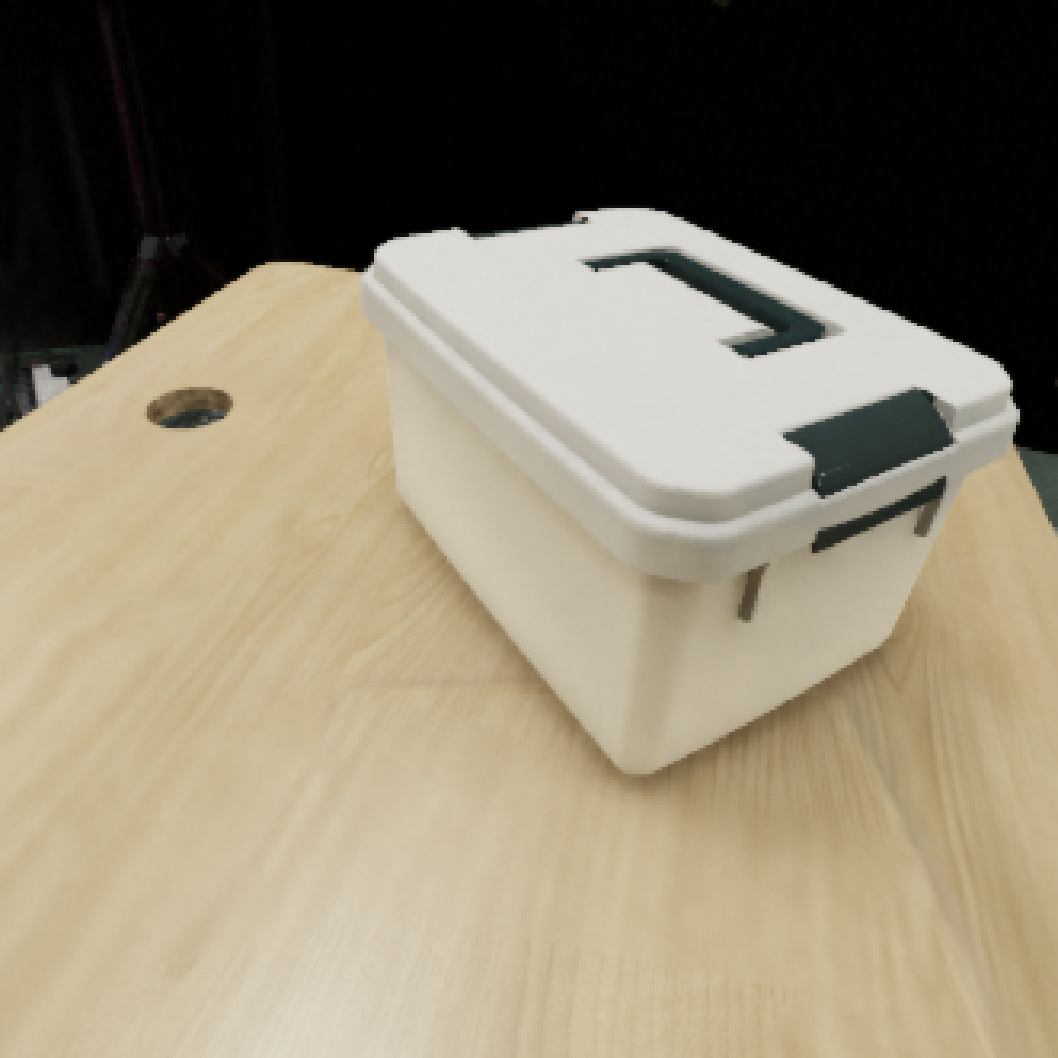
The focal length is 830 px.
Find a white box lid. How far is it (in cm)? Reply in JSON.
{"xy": [711, 365], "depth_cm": 29.4}
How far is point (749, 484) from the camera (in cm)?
23.4
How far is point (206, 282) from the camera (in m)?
1.511
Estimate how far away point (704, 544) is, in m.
0.231
